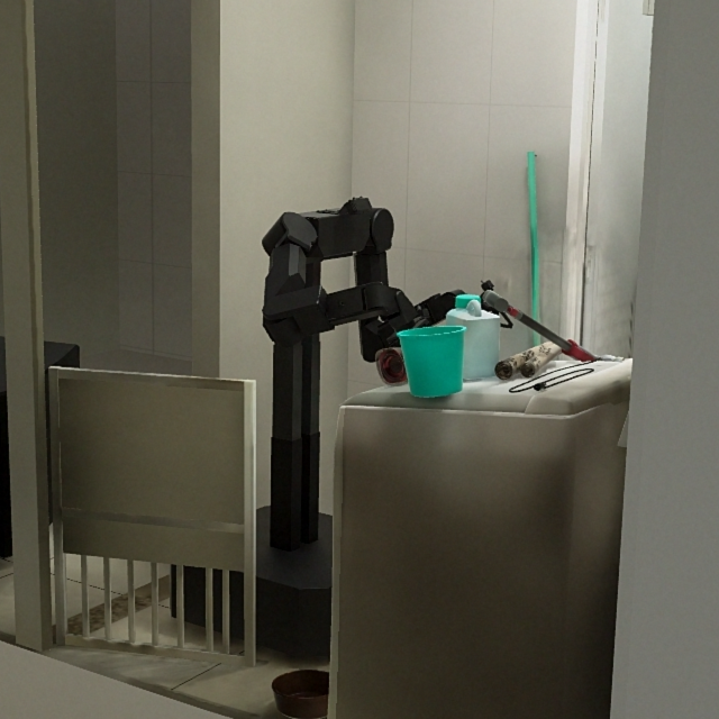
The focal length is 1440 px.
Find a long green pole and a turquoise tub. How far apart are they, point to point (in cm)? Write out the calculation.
Long green pole: at (533, 218), depth ~ 480.1 cm
Turquoise tub: at (422, 347), depth ~ 336.5 cm
Difference across the image ~ 67.5 cm
Depth difference = 480.1 - 336.5 = 143.6 cm
Straight-line distance = sqrt(difference across the image**2 + depth difference**2) = sqrt(67.5**2 + 143.6**2) = 158.7 cm
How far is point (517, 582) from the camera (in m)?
3.30
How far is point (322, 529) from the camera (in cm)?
460.5
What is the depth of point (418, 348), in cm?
337.2
